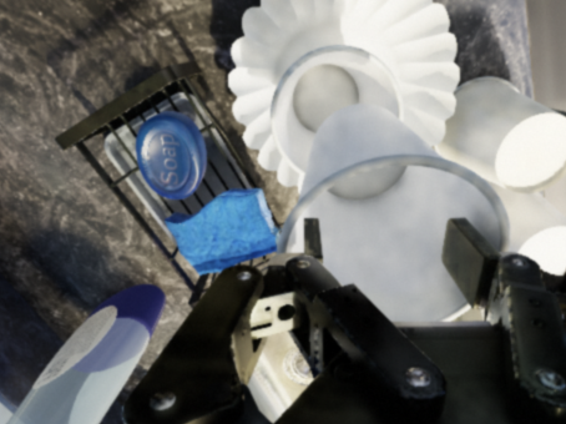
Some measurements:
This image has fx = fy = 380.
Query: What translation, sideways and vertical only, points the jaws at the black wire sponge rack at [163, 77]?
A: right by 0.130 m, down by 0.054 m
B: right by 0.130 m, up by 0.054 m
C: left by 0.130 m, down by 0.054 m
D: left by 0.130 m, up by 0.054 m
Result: D: left by 0.130 m, up by 0.054 m
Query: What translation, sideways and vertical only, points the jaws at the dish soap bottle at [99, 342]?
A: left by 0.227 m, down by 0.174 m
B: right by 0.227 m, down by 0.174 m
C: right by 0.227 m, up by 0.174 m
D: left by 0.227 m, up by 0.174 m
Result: A: left by 0.227 m, down by 0.174 m
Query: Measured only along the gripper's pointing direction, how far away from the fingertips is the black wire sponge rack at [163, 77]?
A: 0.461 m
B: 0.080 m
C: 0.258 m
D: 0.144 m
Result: D: 0.144 m
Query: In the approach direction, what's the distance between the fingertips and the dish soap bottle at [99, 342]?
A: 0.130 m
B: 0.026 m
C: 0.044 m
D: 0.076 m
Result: A: 0.130 m
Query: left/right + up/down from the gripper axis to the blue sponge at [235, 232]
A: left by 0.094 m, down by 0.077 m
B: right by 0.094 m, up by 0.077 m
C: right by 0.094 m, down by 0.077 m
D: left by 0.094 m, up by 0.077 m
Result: A: left by 0.094 m, down by 0.077 m
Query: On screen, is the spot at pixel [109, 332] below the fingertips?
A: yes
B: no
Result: A: yes
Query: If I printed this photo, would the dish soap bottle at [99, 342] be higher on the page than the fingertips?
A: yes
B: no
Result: B: no
